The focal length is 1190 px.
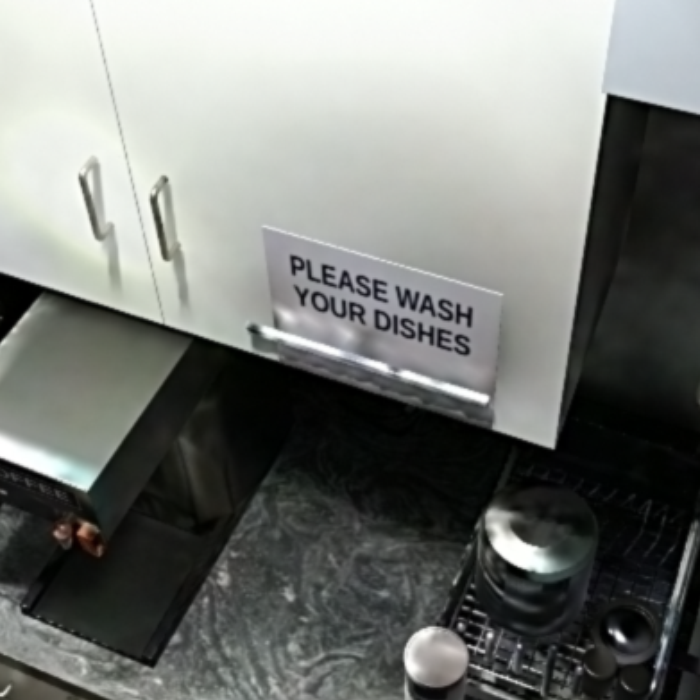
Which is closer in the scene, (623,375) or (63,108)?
(63,108)

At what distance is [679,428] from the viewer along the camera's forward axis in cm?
165.0

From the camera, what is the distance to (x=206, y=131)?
1150 mm

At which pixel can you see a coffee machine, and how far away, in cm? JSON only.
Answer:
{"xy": [29, 423], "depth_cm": 135.5}

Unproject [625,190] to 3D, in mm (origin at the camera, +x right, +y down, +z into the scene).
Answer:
(306, -177, 1305)

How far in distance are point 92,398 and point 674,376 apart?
0.79 metres

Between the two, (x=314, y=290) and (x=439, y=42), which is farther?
(x=314, y=290)

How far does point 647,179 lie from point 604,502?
558 mm

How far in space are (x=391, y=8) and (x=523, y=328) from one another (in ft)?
1.18

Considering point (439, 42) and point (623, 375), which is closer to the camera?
point (439, 42)

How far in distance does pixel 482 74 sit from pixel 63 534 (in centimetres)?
71.3

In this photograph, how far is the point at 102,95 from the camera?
1.17 meters

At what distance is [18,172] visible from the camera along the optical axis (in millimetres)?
1324

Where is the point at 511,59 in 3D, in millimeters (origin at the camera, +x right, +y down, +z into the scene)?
(129, -233, 943)

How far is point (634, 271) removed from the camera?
1524 mm

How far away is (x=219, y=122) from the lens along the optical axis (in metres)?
1.13

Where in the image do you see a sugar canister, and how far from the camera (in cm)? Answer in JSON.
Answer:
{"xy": [443, 668], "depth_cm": 143.0}

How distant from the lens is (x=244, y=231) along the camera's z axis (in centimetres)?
123.7

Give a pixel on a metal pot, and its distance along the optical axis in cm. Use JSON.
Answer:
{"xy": [527, 561], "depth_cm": 146.5}

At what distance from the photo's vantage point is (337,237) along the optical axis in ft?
3.88
